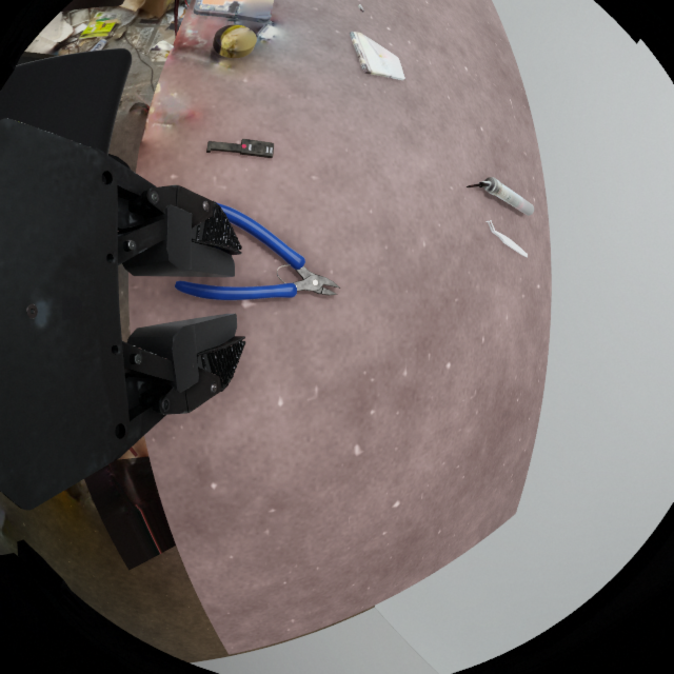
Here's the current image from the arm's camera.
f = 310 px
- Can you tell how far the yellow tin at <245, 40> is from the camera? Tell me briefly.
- Close to 6.8 inches.
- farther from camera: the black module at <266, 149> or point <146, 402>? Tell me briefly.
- The black module at <266, 149>, by depth.
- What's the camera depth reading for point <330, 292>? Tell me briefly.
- Point <330, 292> sits about 9.6 inches away.
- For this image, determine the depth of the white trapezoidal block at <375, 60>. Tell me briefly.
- 9.4 inches.
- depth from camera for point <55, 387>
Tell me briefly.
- Roughly 1.9 inches from the viewpoint.
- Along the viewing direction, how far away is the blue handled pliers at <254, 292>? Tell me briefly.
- It's 8.4 inches away.
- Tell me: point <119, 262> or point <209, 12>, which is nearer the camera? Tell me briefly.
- Point <119, 262> is closer to the camera.
